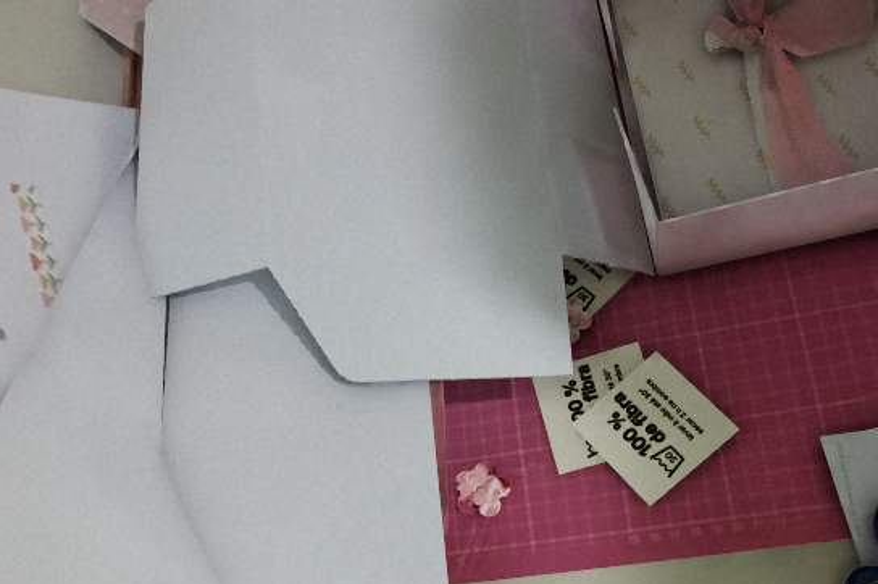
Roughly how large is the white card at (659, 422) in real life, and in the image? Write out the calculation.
Actual span ~ 6.0 cm
Endpoints: (613, 467), (695, 388)
Span in the image = sqrt((695 - 613)**2 + (467 - 388)**2) = 114 px
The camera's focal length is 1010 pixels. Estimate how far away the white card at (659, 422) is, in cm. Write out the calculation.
Distance from the camera = focal length * actual span / span in the image = 1010 * 6.0 / 114 = 53.2 cm
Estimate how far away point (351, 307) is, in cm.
50.9
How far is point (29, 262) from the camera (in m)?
0.495
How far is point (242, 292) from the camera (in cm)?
54.2
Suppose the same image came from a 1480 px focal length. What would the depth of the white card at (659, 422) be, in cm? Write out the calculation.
Distance from the camera = focal length * actual span / span in the image = 1480 * 6.0 / 114 = 77.9 cm
